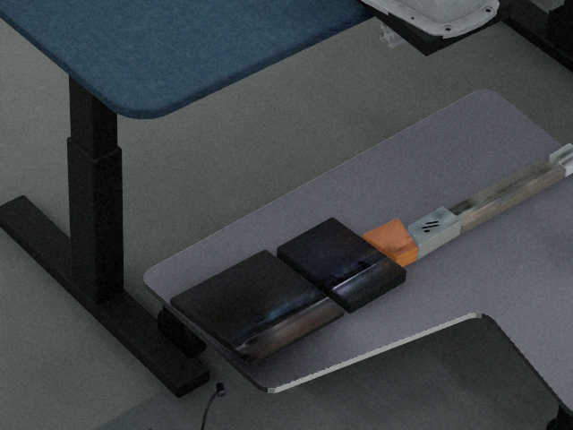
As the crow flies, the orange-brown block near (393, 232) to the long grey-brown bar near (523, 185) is 0.9 ft.
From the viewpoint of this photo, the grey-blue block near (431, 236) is 12.9 ft away.
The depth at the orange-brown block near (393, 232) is 12.9 ft.
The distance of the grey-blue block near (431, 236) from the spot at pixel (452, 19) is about 1.9 ft.
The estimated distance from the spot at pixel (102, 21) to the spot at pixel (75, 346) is 2.4 ft.
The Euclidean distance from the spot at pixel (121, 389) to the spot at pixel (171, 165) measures 1.9 ft.
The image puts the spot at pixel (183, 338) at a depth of 12.9 ft.
